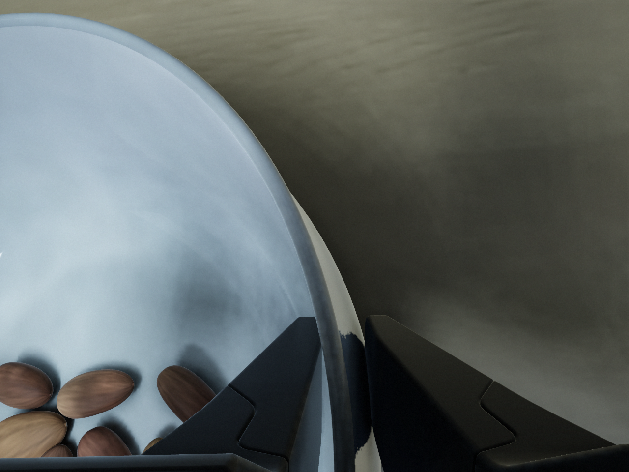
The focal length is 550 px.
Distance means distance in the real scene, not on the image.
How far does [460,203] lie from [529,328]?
41 millimetres

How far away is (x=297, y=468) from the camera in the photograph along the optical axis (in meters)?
0.061

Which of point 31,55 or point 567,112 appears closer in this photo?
point 31,55

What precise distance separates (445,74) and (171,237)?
0.101m

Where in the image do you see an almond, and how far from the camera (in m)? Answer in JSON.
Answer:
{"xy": [118, 386], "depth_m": 0.148}

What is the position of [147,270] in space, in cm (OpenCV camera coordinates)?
(-5.0, 1.0, 16.3)

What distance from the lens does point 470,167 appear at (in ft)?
0.549

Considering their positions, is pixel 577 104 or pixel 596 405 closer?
pixel 596 405

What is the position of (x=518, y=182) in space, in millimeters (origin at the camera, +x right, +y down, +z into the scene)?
(60, -16, 162)

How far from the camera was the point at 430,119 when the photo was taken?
176mm

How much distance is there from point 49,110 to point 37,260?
5.4 centimetres

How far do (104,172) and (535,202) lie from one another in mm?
127

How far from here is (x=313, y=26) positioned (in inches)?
7.84

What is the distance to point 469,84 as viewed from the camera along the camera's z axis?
0.574 feet

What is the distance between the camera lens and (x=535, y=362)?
0.484 feet

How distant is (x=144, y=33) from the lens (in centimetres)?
22.3

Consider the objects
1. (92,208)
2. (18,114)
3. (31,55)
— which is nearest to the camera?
(31,55)

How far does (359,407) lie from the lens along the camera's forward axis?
0.283 ft
